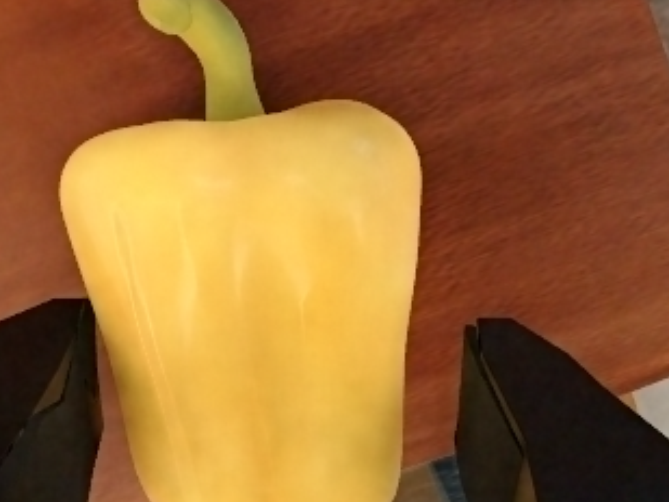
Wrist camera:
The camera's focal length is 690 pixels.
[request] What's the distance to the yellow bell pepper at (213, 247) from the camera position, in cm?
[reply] The camera is 7.4 centimetres from the yellow bell pepper at (213, 247).
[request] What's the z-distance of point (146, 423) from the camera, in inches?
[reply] Close to 3.4 inches.
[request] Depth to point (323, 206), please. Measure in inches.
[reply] 2.9 inches from the camera.
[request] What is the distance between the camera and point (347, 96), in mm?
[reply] 114 millimetres, roughly.
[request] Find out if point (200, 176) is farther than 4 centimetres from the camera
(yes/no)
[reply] yes
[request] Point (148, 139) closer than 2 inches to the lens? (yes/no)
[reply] no
